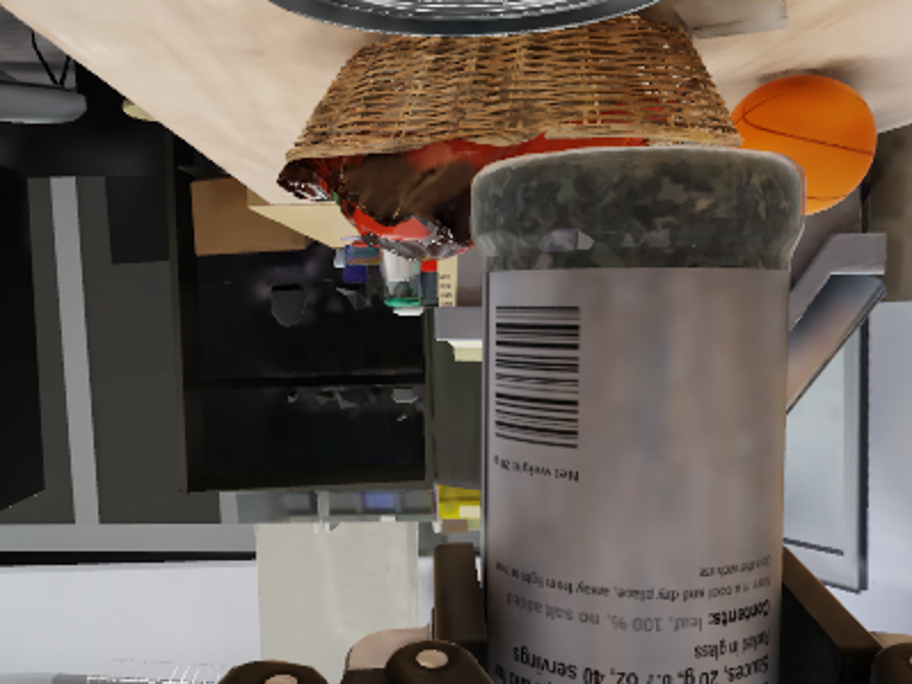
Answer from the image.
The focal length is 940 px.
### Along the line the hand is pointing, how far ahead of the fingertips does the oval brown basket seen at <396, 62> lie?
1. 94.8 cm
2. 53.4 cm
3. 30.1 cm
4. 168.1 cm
3

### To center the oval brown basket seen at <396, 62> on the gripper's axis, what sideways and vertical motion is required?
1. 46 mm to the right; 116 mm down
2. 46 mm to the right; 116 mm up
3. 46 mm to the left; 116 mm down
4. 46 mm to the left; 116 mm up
4

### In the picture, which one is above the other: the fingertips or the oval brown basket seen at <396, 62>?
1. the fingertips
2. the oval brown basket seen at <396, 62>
2

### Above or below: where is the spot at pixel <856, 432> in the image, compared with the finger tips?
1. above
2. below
1

